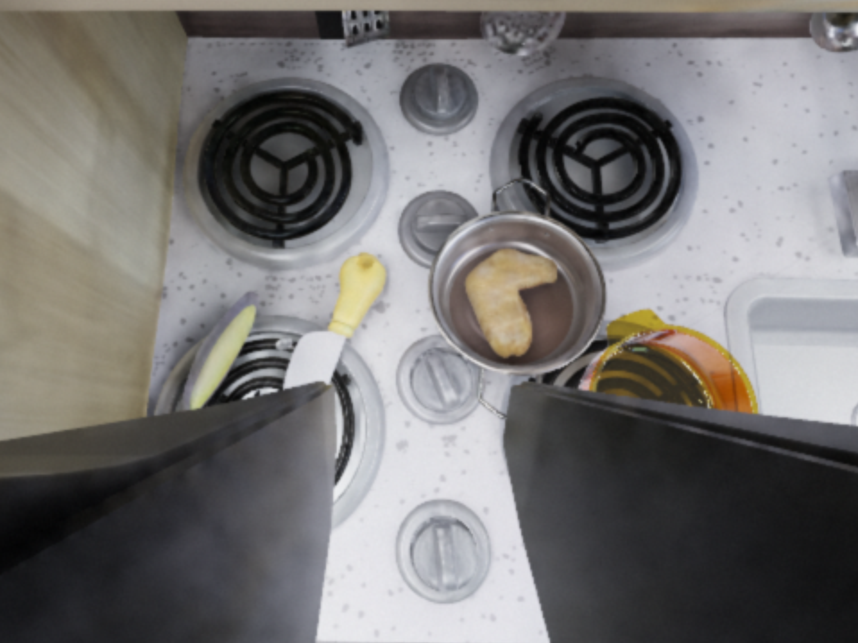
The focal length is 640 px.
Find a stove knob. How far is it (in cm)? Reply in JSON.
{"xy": [445, 371], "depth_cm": 36.9}
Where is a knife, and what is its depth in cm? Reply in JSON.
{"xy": [316, 360], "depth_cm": 37.2}
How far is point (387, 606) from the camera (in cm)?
35.5
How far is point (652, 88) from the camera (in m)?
0.441
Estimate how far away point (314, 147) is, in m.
0.420
